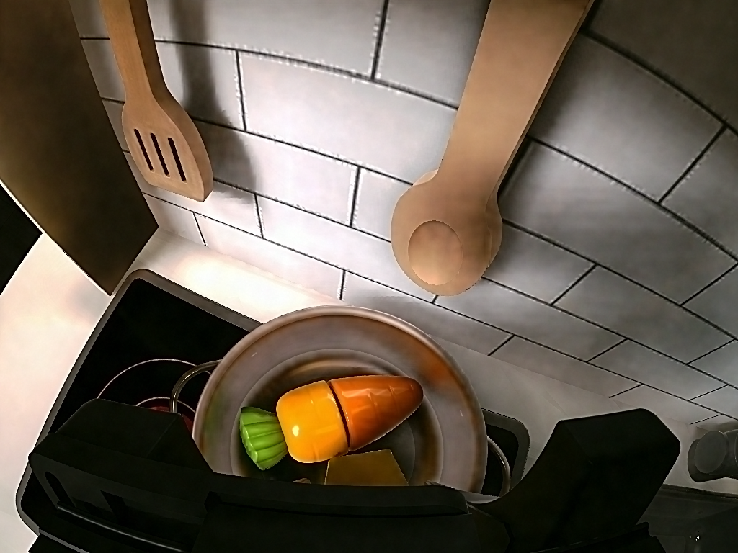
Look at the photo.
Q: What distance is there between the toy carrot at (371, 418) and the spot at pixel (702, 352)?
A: 17.6 centimeters
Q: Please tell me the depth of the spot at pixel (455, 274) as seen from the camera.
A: 12.4 centimeters
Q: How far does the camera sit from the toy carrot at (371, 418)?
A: 15.9 centimeters
